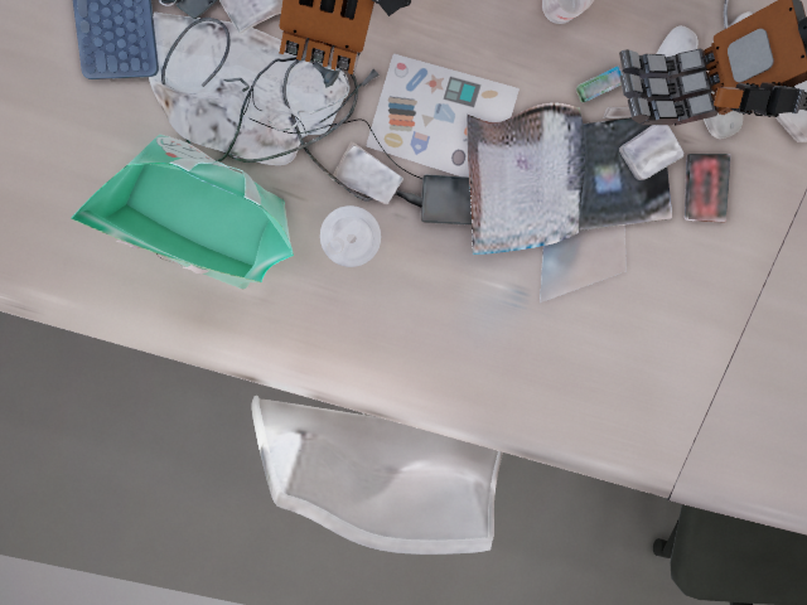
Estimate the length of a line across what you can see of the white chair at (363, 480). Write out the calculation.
True span ≈ 43.5 cm
Endpoints: (262, 464), (494, 501)
Span in the image = √((494 - 262)² + (501 - 464)²) = 235 px
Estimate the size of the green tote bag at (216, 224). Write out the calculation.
True span ≈ 26.2 cm
Endpoints: (116, 174), (284, 258)
Span in the image = √((284 - 116)² + (258 - 174)²) = 188 px
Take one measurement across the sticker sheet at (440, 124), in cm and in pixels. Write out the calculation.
True span ≈ 16.8 cm
Endpoints: (428, 166), (456, 70)
Span in the image = √((456 - 428)² + (166 - 70)²) = 100 px
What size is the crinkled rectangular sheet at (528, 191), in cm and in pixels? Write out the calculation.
True span ≈ 23.8 cm
Endpoints: (524, 111), (531, 248)
Span in the image = √((531 - 524)² + (248 - 111)²) = 137 px
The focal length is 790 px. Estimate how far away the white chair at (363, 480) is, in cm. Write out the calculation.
Depth = focal length · true span / span in the image = 790 · 43.5 / 235 = 146.2 cm
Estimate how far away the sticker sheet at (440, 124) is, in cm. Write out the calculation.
Depth = focal length · true span / span in the image = 790 · 16.8 / 100 = 132.7 cm
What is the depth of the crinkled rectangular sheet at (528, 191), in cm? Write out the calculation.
Depth = focal length · true span / span in the image = 790 · 23.8 / 137 = 137.2 cm
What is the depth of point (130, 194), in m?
1.304
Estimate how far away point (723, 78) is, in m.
1.190
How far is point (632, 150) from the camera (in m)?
1.374
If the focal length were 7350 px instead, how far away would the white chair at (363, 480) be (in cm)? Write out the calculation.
Depth = focal length · true span / span in the image = 7350 · 43.5 / 235 = 1360.5 cm
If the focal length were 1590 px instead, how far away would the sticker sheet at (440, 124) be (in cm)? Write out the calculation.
Depth = focal length · true span / span in the image = 1590 · 16.8 / 100 = 267.1 cm
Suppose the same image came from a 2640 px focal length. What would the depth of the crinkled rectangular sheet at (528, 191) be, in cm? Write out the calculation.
Depth = focal length · true span / span in the image = 2640 · 23.8 / 137 = 458.6 cm
